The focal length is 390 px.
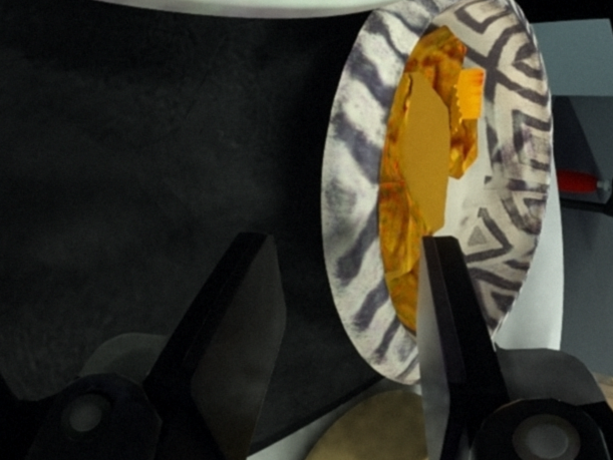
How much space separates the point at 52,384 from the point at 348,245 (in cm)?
8.3

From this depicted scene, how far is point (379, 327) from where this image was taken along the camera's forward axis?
0.097 metres

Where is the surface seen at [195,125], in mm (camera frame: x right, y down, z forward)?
(-29, -26, 96)

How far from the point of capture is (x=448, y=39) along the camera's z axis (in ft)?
0.404

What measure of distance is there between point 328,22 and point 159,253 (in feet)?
0.281

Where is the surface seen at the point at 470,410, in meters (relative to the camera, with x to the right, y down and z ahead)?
(0.015, 0.018, 0.034)

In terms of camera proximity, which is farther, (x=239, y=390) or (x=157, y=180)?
(x=157, y=180)

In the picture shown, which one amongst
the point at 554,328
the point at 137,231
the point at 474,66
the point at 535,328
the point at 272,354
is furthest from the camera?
the point at 554,328

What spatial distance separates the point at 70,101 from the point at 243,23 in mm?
50

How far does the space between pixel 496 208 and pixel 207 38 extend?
0.155 metres

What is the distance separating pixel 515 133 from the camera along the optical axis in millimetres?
167

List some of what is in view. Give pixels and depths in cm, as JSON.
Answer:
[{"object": "corn chip", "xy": [466, 104], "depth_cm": 15.3}]

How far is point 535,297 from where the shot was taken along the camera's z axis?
0.299m

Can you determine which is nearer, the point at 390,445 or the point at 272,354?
the point at 272,354

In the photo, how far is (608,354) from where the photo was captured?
117.8 cm

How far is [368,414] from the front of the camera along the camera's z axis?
0.148 meters

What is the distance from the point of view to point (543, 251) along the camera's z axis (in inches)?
11.50

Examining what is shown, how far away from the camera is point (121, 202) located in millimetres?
88
